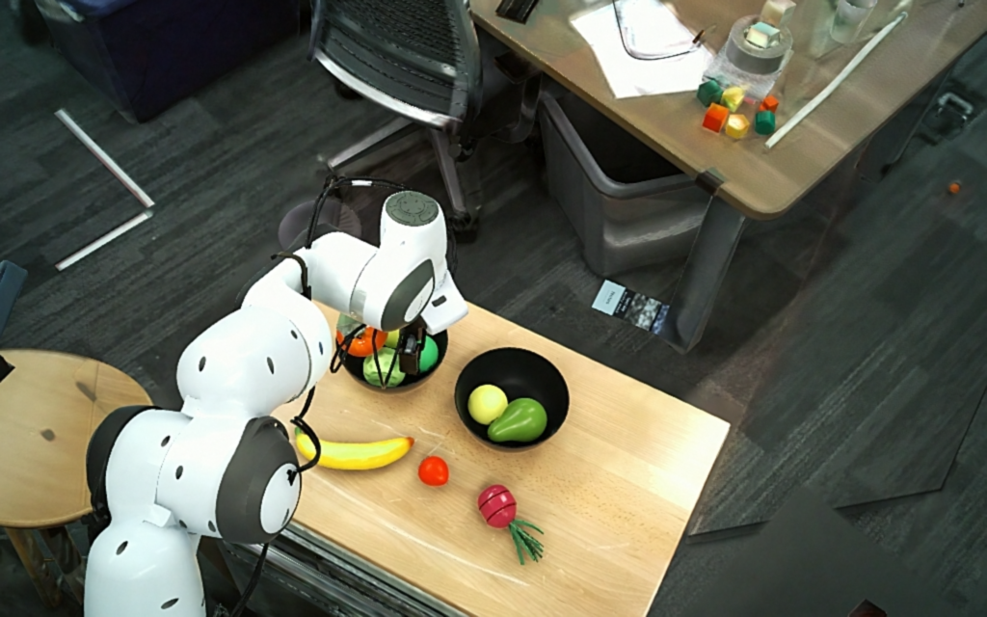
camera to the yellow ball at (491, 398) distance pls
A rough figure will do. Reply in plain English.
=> 1.5 m or so.
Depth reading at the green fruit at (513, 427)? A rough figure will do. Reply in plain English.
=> 1.5 m.
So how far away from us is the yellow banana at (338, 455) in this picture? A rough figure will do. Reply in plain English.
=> 1.5 m or so.
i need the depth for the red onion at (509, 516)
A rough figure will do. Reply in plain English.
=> 1.5 m, roughly.
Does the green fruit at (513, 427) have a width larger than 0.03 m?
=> yes
